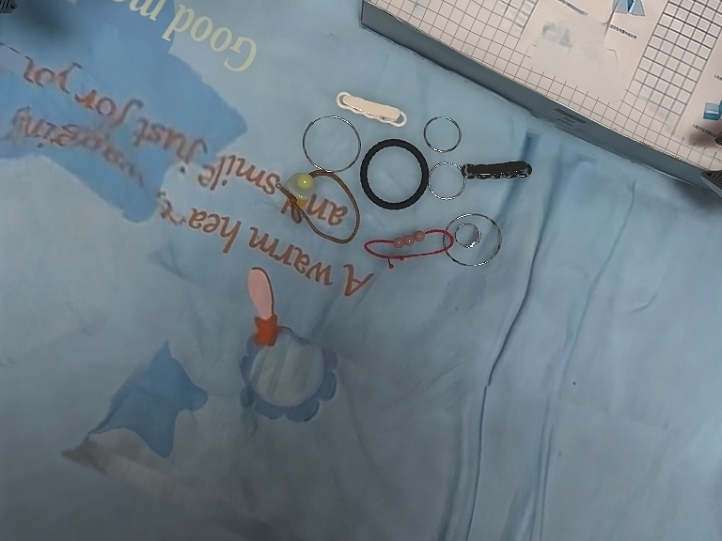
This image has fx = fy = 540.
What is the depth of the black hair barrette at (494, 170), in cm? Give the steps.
True size ≈ 5.7 cm
Edge pixels: (460, 172), (532, 168)
Apparent size = sqrt((532 - 460)^2 + (172 - 168)^2) = 72 px
Depth = focal length * true size / apparent size = 540 * 5.7 / 72 = 42.8 cm
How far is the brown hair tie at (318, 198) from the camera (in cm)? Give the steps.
True size ≈ 6.0 cm
Edge pixels: (305, 173), (342, 244)
Apparent size = sqrt((342 - 305)^2 + (244 - 173)^2) = 80 px
Depth = focal length * true size / apparent size = 540 * 6.0 / 80 = 40.5 cm
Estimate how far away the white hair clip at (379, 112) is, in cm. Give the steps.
True size ≈ 5.9 cm
Edge pixels: (336, 97), (406, 121)
Apparent size = sqrt((406 - 336)^2 + (121 - 97)^2) = 74 px
Depth = focal length * true size / apparent size = 540 * 5.9 / 74 = 43.1 cm
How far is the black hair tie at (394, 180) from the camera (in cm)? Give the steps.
True size ≈ 5.5 cm
Edge pixels: (394, 139), (394, 209)
Apparent size = 209 - 139 = 70 px
Depth = focal length * true size / apparent size = 540 * 5.5 / 70 = 42.4 cm
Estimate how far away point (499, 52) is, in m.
0.442
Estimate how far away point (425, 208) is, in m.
0.438
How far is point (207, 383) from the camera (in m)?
0.372
